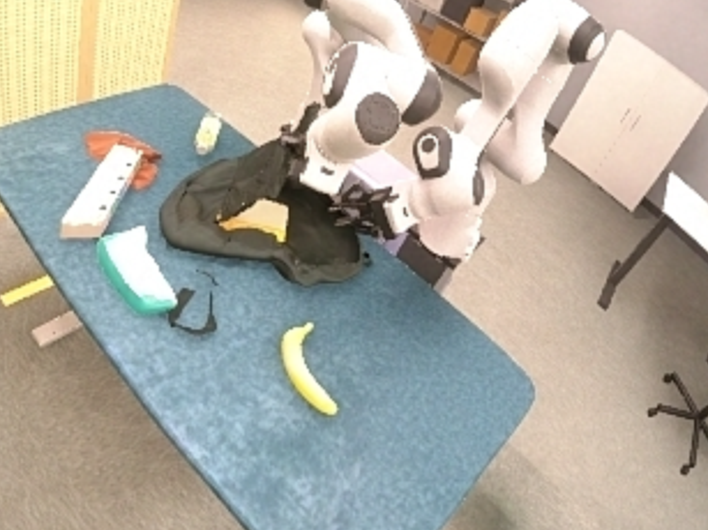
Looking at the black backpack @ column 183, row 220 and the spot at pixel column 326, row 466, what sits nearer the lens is the spot at pixel column 326, row 466.
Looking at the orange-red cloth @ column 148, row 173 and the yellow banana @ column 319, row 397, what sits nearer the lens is the yellow banana.
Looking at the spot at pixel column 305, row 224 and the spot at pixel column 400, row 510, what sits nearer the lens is the spot at pixel column 400, row 510.
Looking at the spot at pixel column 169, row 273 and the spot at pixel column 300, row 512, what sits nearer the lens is the spot at pixel column 300, row 512.
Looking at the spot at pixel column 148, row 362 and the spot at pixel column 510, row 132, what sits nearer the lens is the spot at pixel column 148, row 362.
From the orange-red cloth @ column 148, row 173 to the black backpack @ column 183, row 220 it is 224 mm.
